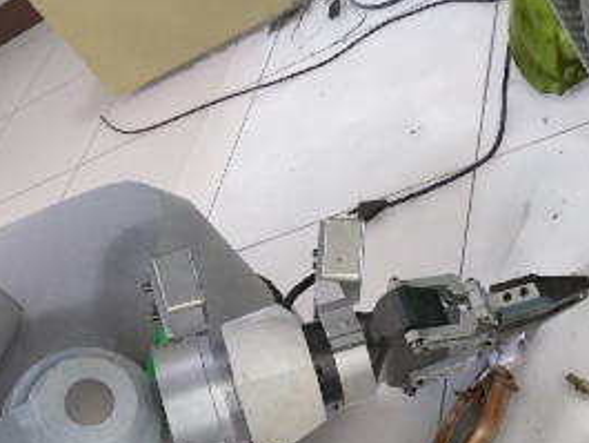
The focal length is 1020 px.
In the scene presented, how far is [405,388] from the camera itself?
2.008 feet

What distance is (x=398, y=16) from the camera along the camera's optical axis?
1433 millimetres

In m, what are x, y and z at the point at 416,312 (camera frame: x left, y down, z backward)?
(-0.066, 0.049, -0.549)

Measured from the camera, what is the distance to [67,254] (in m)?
0.843

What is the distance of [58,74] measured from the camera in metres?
2.277

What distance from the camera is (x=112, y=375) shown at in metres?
0.545

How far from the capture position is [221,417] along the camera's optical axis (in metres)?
0.545

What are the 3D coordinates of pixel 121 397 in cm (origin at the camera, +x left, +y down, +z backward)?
(9.3, 9.4, -53.9)

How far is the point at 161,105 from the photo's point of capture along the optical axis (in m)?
1.759

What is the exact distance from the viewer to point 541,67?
1092 millimetres

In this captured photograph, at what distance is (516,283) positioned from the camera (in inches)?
22.98
